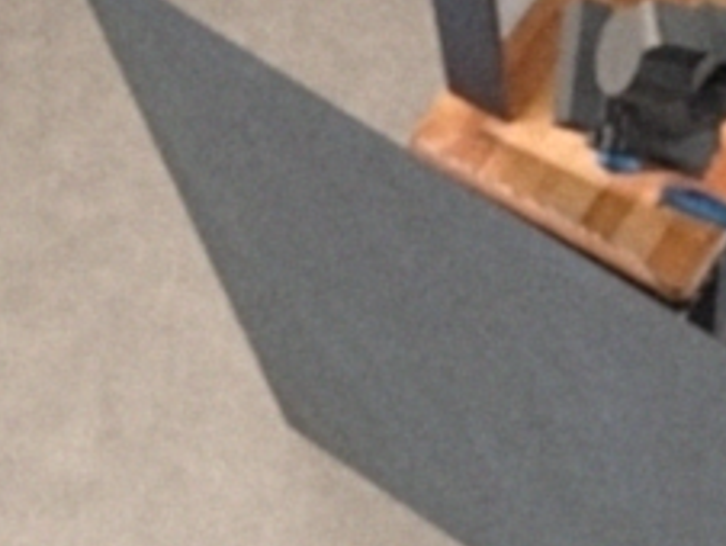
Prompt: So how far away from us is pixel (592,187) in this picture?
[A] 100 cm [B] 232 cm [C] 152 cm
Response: C

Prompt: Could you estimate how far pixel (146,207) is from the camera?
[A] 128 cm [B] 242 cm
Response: B

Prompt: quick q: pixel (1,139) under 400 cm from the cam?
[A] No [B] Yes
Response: B

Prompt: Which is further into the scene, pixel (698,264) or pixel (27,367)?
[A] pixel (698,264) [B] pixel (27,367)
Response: B

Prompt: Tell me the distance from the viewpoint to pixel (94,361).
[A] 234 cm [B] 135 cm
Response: A

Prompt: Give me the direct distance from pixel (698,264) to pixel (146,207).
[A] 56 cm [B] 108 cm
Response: B

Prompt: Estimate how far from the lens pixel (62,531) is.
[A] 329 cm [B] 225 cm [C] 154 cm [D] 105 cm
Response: B

